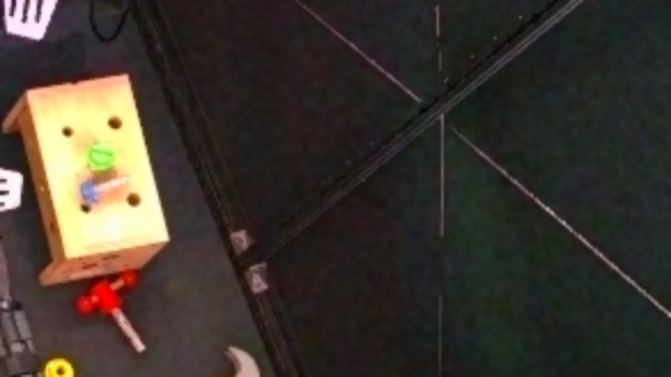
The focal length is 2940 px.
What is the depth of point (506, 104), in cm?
282.8
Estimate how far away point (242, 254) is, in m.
3.499
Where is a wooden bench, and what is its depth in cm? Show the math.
Position in the image: (125, 240)
Endpoints: (61, 85), (107, 273)
Size in pixels = sqrt((107 - 61)^2 + (273 - 85)^2) = 194 px
Real size ≈ 23.9 cm
Depth = focal length * real size / size in pixels = 2940 * 23.9 / 194 = 362.2 cm
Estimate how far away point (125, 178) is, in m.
3.367
